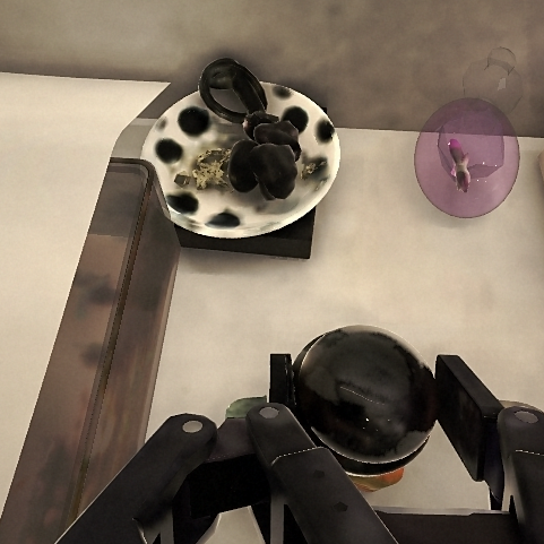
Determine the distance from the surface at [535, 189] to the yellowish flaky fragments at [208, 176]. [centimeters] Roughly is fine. approximately 18 centimetres
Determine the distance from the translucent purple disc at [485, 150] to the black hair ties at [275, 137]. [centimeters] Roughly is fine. approximately 10 centimetres
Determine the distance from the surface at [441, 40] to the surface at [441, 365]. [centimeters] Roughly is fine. approximately 16 centimetres
